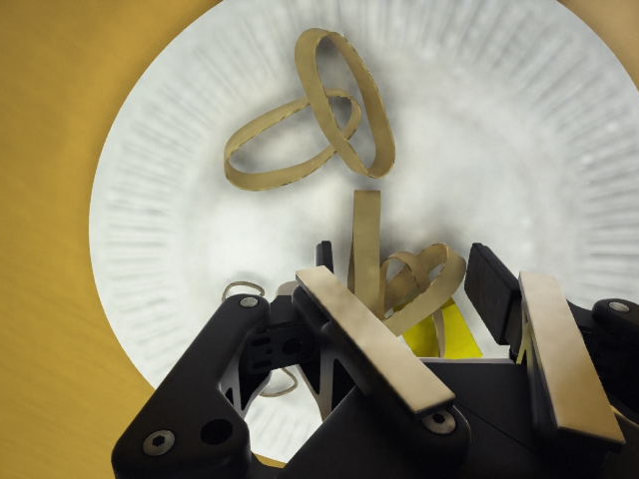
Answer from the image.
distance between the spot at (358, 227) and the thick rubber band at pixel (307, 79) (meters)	0.06
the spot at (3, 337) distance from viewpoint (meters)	0.20
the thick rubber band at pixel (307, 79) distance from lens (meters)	0.13
